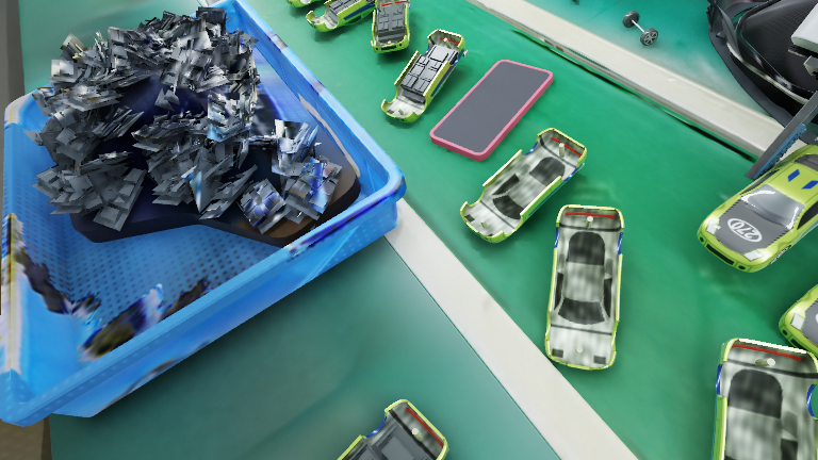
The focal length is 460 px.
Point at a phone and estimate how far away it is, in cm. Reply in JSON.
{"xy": [493, 105], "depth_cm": 56.8}
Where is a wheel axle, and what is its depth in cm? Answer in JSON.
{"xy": [650, 34], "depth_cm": 56.6}
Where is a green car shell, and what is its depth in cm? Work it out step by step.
Position in the image: (584, 275)
Edge pixels: (579, 368), (591, 206)
Size in the image = √((591 − 579)² + (368 − 206)²) = 162 px
Real size ≈ 14.0 cm
Depth = focal length × real size ÷ size in the image = 460 × 14.0 ÷ 162 = 39.8 cm
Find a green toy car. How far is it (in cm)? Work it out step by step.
Position in the image: (762, 226)
Edge pixels: (750, 183), (795, 243)
Size in the image = √((795 − 750)² + (243 − 183)²) = 75 px
Real size ≈ 5.8 cm
Depth = focal length × real size ÷ size in the image = 460 × 5.8 ÷ 75 = 35.6 cm
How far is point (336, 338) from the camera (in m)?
0.428
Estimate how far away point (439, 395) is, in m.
0.378
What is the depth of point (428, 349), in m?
0.403
